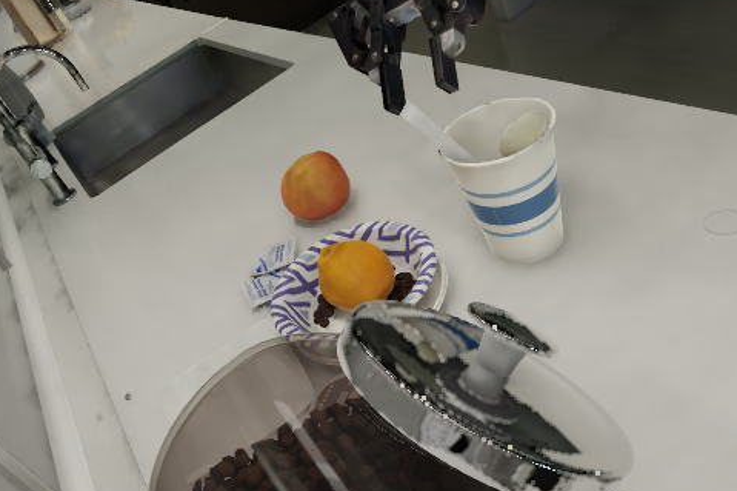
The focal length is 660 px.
How broad is the red orange fruit seen at (317, 197)?
=> The real-world width of the red orange fruit seen at (317, 197) is close to 7.3 cm.
Tell me the distance between the camera and the orange seen at (353, 262).
=> The orange seen at (353, 262) appears at a camera distance of 54.1 cm.
How far would I have to move to get from the red orange fruit seen at (317, 197) to the orange seen at (353, 262) in a straight line?
=> The red orange fruit seen at (317, 197) and the orange seen at (353, 262) sit about 16.7 cm from each other.
What's the distance to the red orange fruit seen at (317, 197) from the camera position?
=> In camera coordinates, the red orange fruit seen at (317, 197) has a depth of 69.1 cm.
